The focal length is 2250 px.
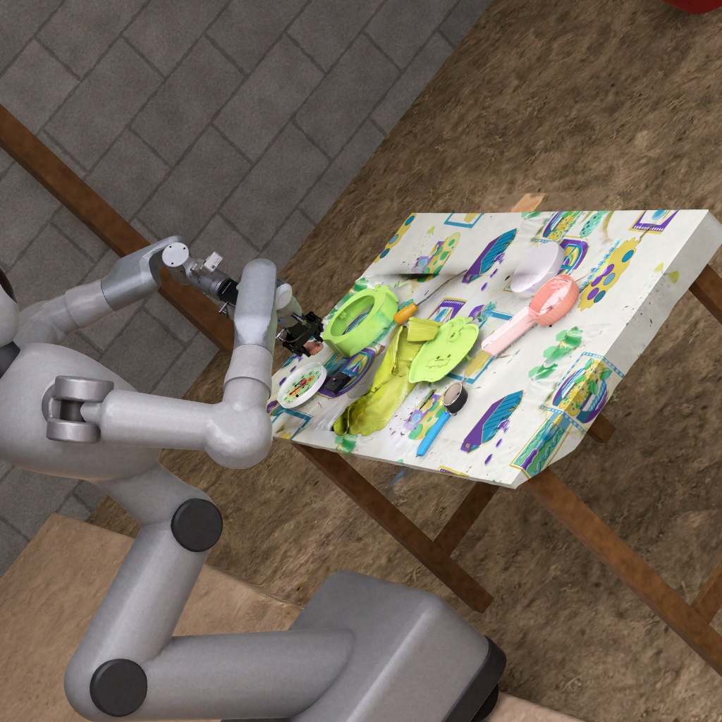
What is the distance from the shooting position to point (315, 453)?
4813 millimetres

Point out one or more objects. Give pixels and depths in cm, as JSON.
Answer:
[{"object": "white round container", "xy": [530, 268], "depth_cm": 429.4}, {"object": "green rag", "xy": [385, 402], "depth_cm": 437.7}, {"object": "green apple shaped cover", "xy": [450, 339], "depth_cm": 433.2}]

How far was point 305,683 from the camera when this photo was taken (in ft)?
14.676

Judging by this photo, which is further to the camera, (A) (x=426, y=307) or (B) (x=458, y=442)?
(A) (x=426, y=307)

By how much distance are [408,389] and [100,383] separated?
642 millimetres

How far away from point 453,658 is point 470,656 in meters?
0.039

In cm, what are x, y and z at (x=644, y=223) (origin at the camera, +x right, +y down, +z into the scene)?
(52.0, -25.2, 413.7)

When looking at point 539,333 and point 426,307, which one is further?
point 426,307

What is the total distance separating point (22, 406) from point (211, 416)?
36.6 centimetres

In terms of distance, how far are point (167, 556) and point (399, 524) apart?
2.389 ft

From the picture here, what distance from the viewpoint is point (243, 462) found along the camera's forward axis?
4037 millimetres

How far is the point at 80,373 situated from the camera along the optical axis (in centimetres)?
415.1

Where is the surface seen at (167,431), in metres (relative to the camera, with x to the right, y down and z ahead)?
(-0.347, 0.126, 4.037)

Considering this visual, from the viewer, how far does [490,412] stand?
406.8 centimetres

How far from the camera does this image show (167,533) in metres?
4.361

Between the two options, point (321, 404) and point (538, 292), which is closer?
point (538, 292)

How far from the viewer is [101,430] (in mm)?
4053

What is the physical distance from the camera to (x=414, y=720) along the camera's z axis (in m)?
4.427
